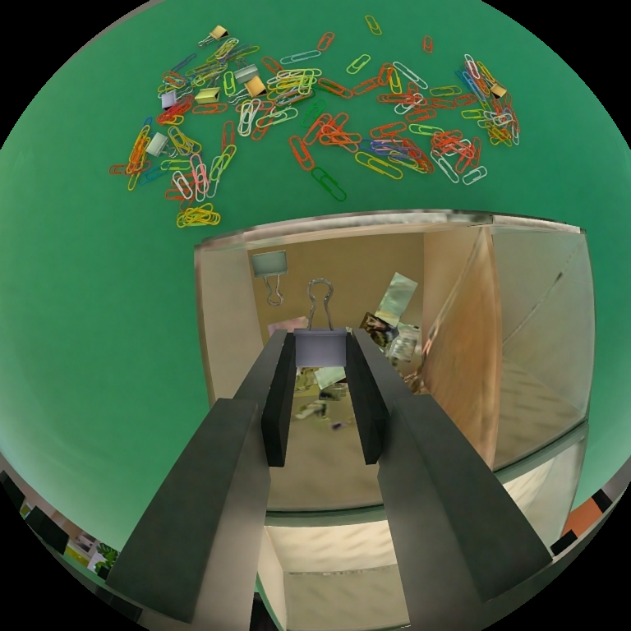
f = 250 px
Input: For this image, determine the depth of the lavender binder clip at (316, 348). Answer in centimetres. Reply in plain English.
Output: About 7.6 centimeters from the camera.
Input: Measure the mint green binder clip at (278, 258) to the spot at pixel (283, 513), straight line. Answer in centimetres. Reply in plain English.
Output: About 10.8 centimeters.
Input: Need the closer of the spot at pixel (283, 513) and the mint green binder clip at (278, 258) to the camera. Reply in plain English.
Output: I'd say the spot at pixel (283, 513).
Input: How far is the spot at pixel (361, 552) away from the lavender binder clip at (316, 348)? Answer in centimetres. Reply in plain English.
Output: Approximately 12.3 centimeters.
